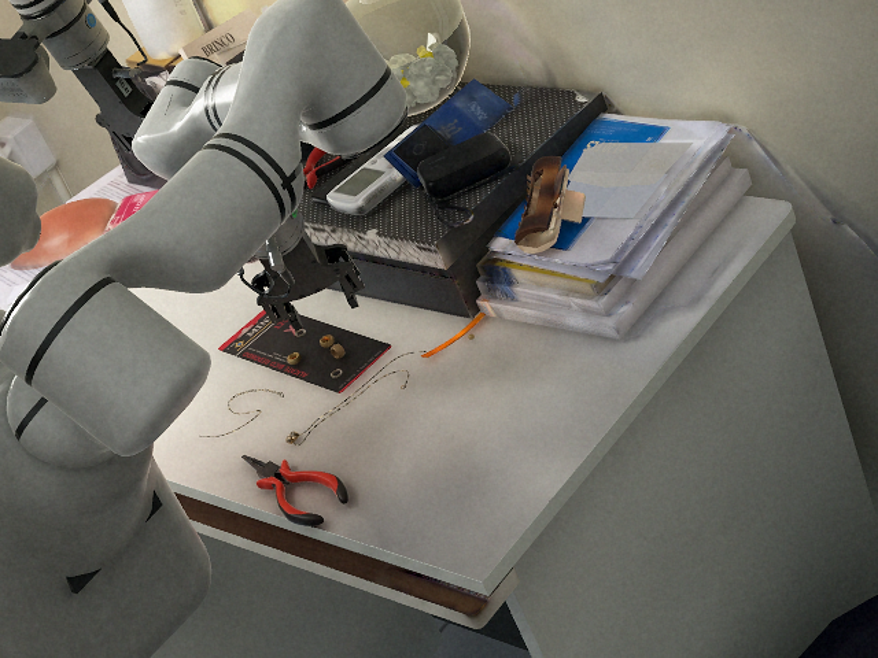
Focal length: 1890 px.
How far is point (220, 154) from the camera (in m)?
1.167
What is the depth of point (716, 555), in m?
1.752
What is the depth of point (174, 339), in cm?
110.2
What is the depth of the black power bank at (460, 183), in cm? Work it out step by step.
Physical size: about 8.6 cm
Opposite edges: (428, 199), (510, 161)
Apparent size = sqrt((510 - 428)^2 + (199 - 161)^2) = 90 px
Distance from the camera = focal length * physical size / apparent size = 1890 * 8.6 / 90 = 180.6 cm
